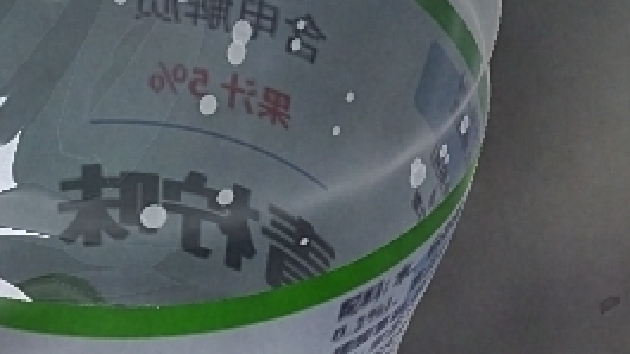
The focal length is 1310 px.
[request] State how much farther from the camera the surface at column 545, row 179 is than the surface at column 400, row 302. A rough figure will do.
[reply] approx. 9 cm
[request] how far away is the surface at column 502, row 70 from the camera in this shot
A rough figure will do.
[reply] approx. 18 cm
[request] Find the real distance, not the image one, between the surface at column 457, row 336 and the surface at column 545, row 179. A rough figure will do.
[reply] approx. 3 cm
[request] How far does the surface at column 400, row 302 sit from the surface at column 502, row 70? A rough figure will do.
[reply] approx. 8 cm
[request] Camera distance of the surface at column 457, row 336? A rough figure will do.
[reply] approx. 22 cm
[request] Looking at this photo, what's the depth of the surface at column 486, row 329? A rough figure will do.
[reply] approx. 22 cm
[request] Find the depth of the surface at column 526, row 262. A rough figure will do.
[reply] approx. 21 cm
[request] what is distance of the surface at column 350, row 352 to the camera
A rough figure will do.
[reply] approx. 11 cm
